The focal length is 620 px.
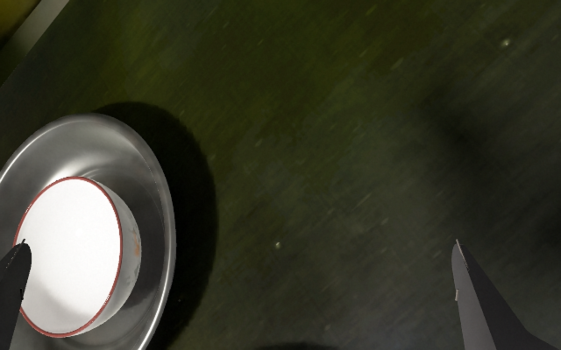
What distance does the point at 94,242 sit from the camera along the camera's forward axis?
369mm

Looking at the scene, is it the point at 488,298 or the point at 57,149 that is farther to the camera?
the point at 57,149

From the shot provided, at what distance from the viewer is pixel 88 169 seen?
1.282 ft

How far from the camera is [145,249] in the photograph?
358mm

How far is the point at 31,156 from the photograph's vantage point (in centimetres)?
38.9

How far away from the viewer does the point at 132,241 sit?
0.324m

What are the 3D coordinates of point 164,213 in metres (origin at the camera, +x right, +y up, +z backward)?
(-0.060, -0.020, -0.317)

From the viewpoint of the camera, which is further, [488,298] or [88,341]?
[88,341]

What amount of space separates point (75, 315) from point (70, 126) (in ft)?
0.365

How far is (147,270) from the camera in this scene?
0.354 meters

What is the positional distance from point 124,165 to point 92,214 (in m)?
0.035

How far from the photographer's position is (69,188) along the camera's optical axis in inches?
14.00

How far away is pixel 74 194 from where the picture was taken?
36.1 centimetres

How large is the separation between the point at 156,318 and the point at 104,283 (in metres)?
0.066

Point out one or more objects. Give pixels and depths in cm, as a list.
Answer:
- white bowl (105, 239): 36.5 cm

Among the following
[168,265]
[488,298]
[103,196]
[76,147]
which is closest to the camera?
[488,298]

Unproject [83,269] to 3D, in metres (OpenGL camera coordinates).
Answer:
(-0.117, -0.056, -0.368)

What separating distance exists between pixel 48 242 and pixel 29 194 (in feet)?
0.161
